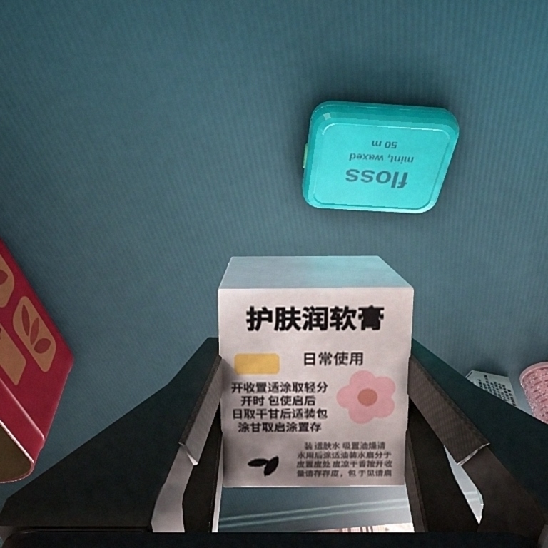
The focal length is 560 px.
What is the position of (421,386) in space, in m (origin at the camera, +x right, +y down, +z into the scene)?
(0.032, 0.025, 0.123)

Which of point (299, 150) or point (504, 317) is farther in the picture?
point (504, 317)

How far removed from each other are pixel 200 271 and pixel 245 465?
0.131 metres

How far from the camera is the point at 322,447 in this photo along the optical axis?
13.7 cm

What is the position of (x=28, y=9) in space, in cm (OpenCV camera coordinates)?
(-7.7, -8.3, 17.6)

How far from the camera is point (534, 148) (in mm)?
214

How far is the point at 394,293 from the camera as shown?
0.423ft

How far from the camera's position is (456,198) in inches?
9.03

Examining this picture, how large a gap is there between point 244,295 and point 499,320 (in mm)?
197

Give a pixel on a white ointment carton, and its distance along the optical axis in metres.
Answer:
[306, 354], 0.132 metres

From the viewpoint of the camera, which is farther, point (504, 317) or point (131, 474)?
point (504, 317)

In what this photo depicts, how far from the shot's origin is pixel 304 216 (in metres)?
0.235

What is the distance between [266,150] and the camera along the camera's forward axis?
0.213 meters

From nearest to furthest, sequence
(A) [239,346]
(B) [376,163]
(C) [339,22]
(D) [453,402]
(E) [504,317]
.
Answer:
1. (D) [453,402]
2. (A) [239,346]
3. (C) [339,22]
4. (B) [376,163]
5. (E) [504,317]

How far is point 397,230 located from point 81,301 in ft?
0.500

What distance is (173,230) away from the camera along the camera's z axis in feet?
0.785

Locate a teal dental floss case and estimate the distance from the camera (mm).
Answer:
(402,140), 196 mm

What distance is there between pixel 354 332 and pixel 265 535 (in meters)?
0.066

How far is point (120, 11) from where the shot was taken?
17.7 centimetres
